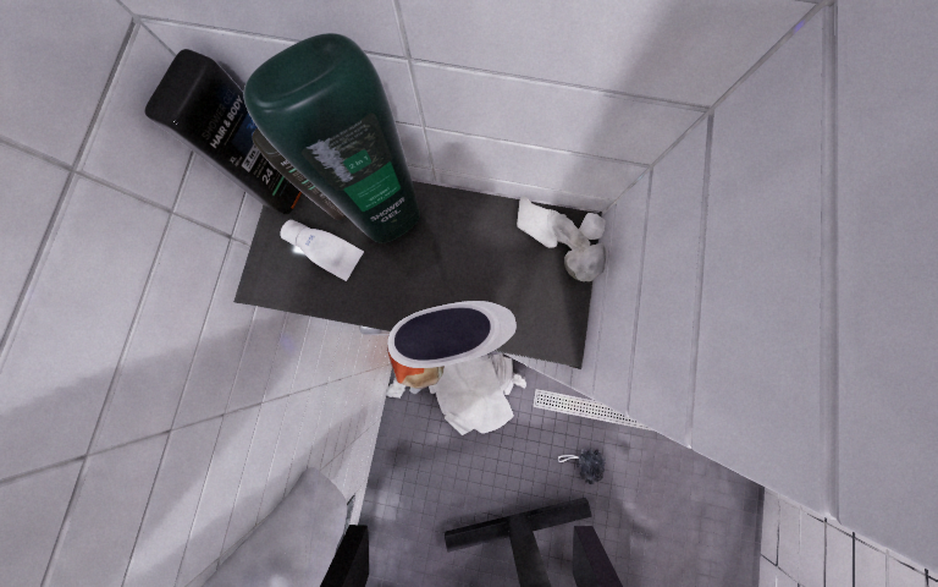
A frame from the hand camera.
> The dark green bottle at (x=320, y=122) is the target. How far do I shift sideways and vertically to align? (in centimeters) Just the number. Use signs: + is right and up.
(-9.3, 19.8)
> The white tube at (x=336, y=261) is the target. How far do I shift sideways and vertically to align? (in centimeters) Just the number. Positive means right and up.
(-16.9, 11.7)
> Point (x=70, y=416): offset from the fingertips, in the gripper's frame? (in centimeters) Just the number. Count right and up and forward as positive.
(-32.5, -1.1, 11.5)
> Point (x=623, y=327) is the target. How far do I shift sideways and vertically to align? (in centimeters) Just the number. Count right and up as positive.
(14.9, 5.2)
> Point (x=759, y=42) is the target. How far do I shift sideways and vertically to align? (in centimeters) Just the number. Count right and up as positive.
(16.5, 23.8)
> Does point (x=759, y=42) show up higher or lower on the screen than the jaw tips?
higher
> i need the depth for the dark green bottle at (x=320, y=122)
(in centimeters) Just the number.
18.8
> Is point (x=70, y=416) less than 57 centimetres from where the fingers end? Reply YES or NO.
YES
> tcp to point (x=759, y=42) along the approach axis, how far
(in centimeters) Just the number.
6.4
